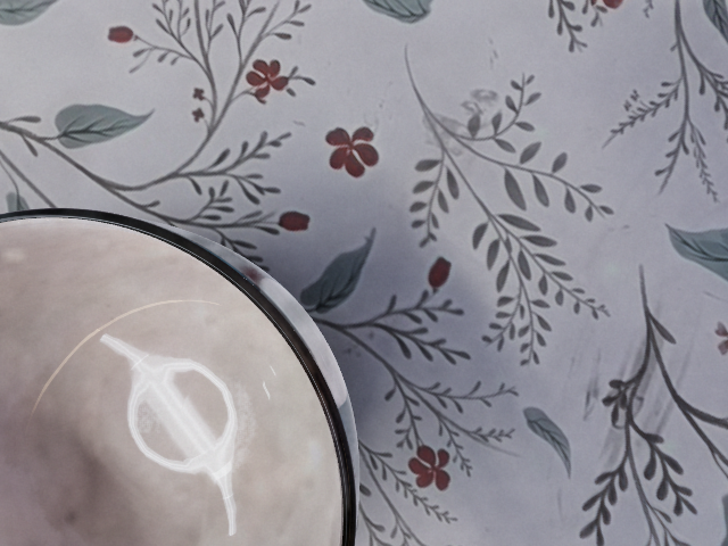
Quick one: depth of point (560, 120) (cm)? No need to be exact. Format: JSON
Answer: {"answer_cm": 15}
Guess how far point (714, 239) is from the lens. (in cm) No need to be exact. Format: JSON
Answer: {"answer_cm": 14}
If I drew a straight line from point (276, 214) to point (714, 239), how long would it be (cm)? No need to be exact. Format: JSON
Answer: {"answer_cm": 14}
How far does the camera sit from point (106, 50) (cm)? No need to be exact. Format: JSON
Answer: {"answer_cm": 15}
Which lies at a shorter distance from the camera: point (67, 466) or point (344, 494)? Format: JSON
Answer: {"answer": "point (344, 494)"}
